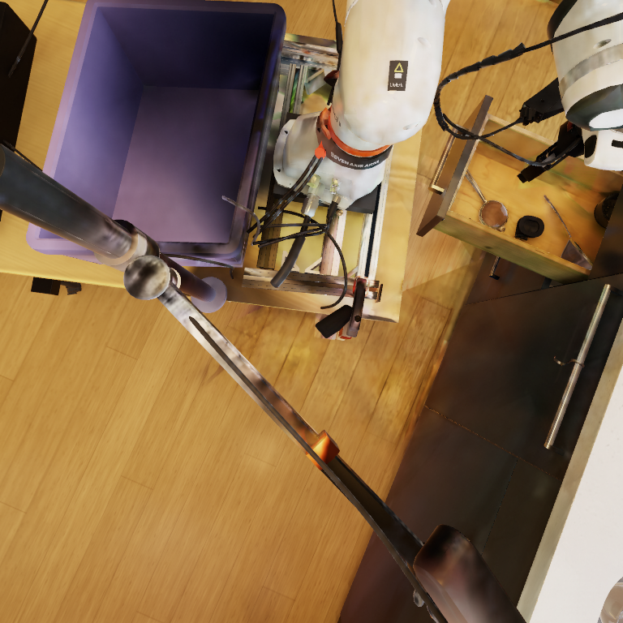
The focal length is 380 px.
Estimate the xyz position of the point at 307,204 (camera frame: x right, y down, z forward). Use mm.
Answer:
(-7, -201, 709)

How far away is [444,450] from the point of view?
1.124 m

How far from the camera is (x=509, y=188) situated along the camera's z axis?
3.160 ft

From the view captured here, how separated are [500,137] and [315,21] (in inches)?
46.19

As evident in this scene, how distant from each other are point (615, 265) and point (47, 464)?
1919mm

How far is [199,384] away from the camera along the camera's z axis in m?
1.504

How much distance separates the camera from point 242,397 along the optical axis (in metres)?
1.505

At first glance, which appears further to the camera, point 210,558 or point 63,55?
point 210,558

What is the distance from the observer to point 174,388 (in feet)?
4.923

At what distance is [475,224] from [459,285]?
0.743 metres

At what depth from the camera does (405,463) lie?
4.477 feet

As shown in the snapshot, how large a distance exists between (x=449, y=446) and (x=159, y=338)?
113.3 cm

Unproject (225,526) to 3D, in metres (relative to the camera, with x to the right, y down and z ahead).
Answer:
(-0.334, 0.840, 1.468)

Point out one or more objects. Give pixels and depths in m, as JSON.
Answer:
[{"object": "small mesh strainer", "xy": [493, 216], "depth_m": 0.935}, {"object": "conical strainer", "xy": [569, 252], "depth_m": 0.918}, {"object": "black round lid", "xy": [535, 229], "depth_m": 0.945}]

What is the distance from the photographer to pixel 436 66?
38.5cm

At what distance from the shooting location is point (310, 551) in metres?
1.471

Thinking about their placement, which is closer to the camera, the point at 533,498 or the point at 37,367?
the point at 533,498

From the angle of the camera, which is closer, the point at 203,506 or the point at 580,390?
the point at 580,390
